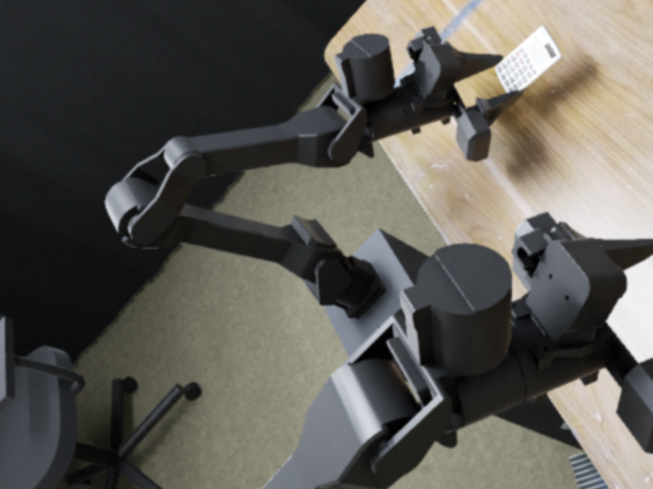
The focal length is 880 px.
Prompt: Which of the two, pixel <14, 103> or the calculator at pixel <539, 42>, is further from the camera?
Response: pixel <14, 103>

Prompt: Which of the two, pixel <636, 98> or pixel <313, 37>, is further from the camera?
Response: pixel <313, 37>

Prompt: Which of the two, pixel <457, 25> or pixel <234, 384>, is further from the camera?
Response: pixel <234, 384>

Prompt: Which of the two, pixel <432, 176> or pixel <210, 407>, is further from the camera?
Response: pixel <210, 407>

Prompt: What's the straight distance from pixel <234, 384> over to pixel <636, 98> in meters? A rough figure will do.
Response: 1.9 m

Prompt: Compute the norm of the vector from pixel <14, 103> to the calculator at pixel <539, 42>. In meters, please. A rough figure will do.
Response: 2.0 m

